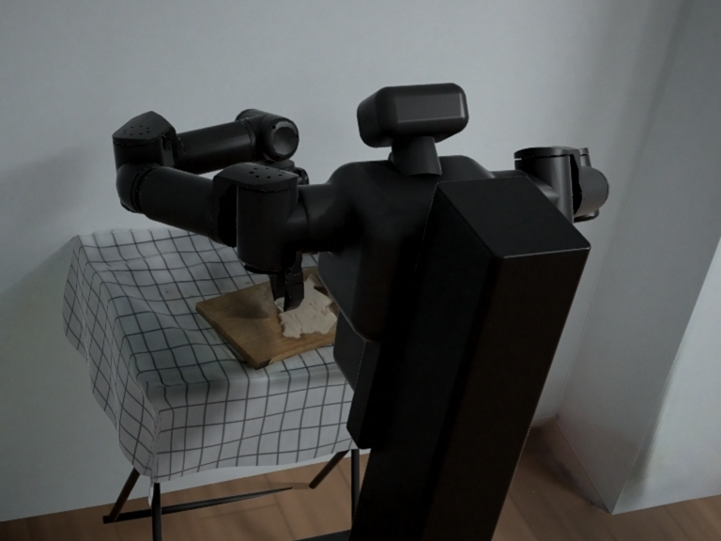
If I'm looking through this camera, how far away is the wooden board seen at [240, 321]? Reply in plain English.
The distance from the camera to the wooden board seen at [240, 321] comes out to 2.33 metres.
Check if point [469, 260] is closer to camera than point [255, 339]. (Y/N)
Y
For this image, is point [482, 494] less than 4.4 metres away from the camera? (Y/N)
Y
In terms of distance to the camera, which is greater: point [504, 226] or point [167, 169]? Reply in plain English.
Of point [504, 226] and point [167, 169], the camera is farther from point [167, 169].
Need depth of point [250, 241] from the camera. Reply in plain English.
From where the picture was taken, point [250, 241] is about 1.79 metres away.
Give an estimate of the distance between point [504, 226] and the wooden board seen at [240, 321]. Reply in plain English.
Taking depth into account, point [504, 226] and the wooden board seen at [240, 321] are 0.83 metres apart.
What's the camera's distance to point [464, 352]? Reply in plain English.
Point [464, 352] sits 1.66 metres from the camera.
